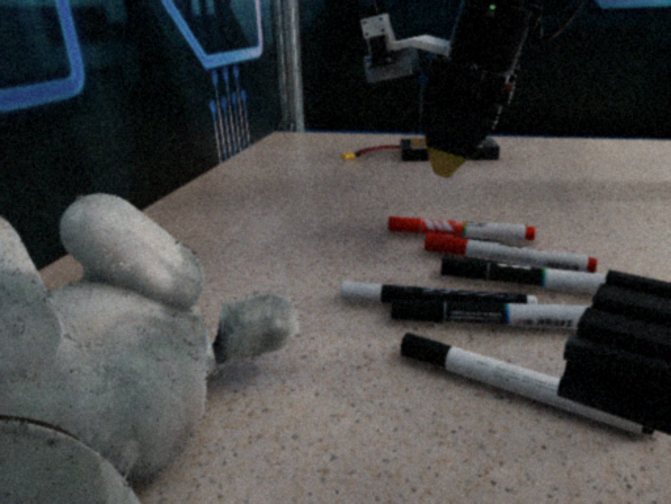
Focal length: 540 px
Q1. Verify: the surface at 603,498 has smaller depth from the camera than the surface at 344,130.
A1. Yes

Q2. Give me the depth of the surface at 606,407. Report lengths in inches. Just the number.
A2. 6

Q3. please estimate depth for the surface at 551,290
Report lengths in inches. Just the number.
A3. 17

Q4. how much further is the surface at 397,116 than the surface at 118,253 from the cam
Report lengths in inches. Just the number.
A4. 30

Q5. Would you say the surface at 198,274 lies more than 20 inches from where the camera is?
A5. No

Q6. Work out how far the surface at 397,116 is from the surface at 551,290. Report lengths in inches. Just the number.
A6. 26

